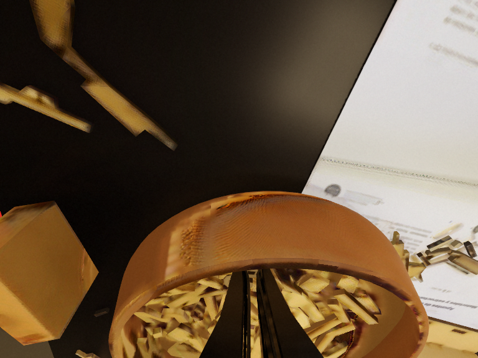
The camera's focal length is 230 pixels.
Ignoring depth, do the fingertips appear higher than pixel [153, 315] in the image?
Yes.
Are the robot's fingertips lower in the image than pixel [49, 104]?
Yes.
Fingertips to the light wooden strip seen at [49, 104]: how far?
11.6 cm from the fingertips.
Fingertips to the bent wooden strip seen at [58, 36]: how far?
12.6 cm from the fingertips.
